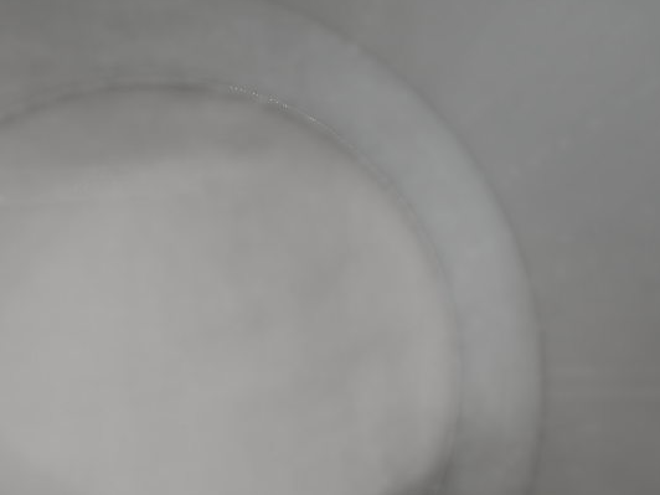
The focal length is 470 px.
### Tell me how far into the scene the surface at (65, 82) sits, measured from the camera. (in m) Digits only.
0.079

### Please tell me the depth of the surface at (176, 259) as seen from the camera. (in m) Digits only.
0.076

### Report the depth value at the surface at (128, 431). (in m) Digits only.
0.066

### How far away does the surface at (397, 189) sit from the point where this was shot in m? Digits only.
0.091

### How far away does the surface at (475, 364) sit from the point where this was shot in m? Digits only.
0.082

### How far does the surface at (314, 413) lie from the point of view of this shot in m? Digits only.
0.074

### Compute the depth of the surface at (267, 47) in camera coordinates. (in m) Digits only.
0.085

